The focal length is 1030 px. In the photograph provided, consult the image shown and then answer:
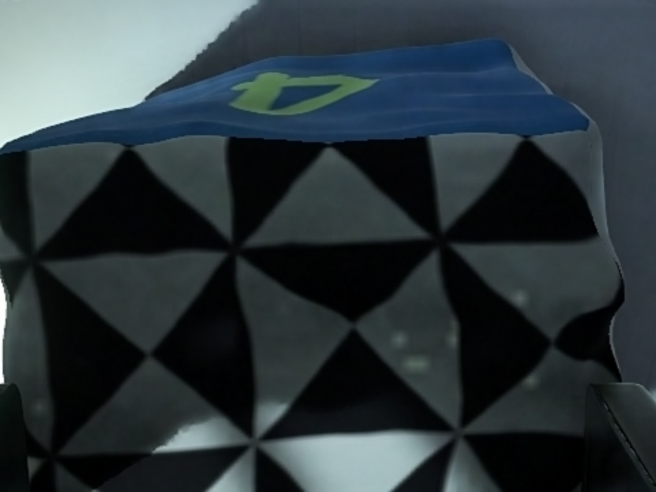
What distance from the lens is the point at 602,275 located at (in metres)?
0.128

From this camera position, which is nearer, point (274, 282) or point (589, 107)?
point (274, 282)

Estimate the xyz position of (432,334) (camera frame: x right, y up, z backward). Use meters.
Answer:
(0.013, -0.011, -0.132)

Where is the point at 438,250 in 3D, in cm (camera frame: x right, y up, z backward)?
(1.4, -0.1, -12.8)

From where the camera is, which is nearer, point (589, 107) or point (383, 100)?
point (383, 100)

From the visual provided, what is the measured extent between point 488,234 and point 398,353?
2.0 centimetres

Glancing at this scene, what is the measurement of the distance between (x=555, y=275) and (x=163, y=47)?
10.8cm

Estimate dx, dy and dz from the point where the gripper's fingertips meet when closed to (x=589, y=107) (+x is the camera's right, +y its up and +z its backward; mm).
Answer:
(55, 53, -70)

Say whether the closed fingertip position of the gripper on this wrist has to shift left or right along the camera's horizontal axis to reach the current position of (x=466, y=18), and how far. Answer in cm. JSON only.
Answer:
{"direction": "right", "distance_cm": 3.0}

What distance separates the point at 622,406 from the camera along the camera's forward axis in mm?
114

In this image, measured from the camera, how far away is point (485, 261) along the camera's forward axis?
128 millimetres

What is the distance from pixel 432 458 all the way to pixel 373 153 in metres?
0.040

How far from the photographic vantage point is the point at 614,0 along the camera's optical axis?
7.90 inches

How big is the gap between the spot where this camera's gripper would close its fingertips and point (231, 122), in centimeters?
4.3

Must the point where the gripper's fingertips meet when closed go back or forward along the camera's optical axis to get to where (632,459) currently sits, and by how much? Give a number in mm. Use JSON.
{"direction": "back", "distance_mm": 36}

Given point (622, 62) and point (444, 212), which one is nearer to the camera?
point (444, 212)

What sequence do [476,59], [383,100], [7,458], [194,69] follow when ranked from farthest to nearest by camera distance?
1. [194,69]
2. [476,59]
3. [383,100]
4. [7,458]

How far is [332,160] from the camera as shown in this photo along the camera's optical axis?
0.127 m

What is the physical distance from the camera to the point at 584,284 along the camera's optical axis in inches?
5.04

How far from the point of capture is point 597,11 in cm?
20.1

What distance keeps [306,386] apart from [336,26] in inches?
3.65

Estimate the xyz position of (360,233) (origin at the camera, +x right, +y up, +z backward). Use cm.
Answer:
(0.4, 0.2, -12.8)

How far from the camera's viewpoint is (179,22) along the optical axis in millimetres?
205

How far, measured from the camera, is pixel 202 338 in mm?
132

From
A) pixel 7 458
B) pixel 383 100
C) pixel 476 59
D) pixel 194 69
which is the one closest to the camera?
pixel 7 458
